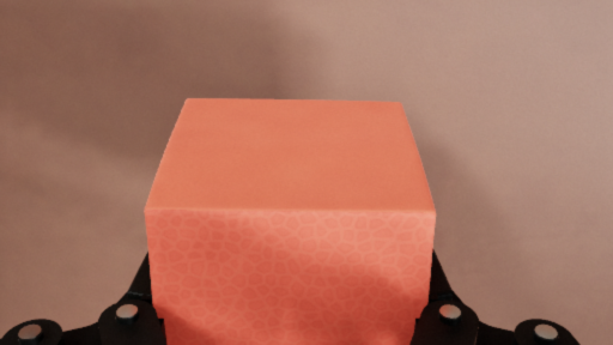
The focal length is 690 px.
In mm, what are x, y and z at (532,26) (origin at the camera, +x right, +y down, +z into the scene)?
(77, -50, 235)

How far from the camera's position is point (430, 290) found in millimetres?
154

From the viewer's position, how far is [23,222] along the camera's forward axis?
0.896ft

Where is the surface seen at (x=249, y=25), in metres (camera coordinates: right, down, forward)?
(-0.020, -0.050, 0.236)

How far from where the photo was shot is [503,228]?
272 millimetres

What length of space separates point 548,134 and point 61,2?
7.06 inches

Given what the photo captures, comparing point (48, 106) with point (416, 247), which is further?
point (48, 106)

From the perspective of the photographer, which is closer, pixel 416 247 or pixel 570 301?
pixel 416 247

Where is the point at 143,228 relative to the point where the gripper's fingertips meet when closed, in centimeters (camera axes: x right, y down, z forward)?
(-6.1, 0.3, 8.1)

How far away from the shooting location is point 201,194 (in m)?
0.145

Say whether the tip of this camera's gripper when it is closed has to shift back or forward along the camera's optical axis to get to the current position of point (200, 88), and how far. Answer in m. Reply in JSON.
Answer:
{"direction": "forward", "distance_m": 0.054}

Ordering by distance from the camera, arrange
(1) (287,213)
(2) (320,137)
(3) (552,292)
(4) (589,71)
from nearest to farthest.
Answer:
(1) (287,213), (2) (320,137), (4) (589,71), (3) (552,292)

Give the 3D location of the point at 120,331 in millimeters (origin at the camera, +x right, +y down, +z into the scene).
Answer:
(-38, 33, 141)

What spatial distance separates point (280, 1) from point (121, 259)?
4.90 inches

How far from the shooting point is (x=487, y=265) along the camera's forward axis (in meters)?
0.280

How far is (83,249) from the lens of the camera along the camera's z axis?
0.279m

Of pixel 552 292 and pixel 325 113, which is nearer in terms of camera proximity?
pixel 325 113

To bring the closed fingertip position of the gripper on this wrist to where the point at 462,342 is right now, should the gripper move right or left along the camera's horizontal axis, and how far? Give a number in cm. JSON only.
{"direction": "right", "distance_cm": 3.5}

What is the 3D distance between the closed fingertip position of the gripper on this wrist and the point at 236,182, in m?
0.048

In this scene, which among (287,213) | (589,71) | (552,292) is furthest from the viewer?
(552,292)

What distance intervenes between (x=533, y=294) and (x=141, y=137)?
0.171 metres

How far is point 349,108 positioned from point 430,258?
5.7cm

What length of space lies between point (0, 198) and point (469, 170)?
18.2cm

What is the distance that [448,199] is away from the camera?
0.266 meters

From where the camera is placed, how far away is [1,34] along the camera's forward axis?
0.782 ft

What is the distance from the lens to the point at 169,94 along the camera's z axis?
0.248m

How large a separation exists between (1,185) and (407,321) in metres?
0.182
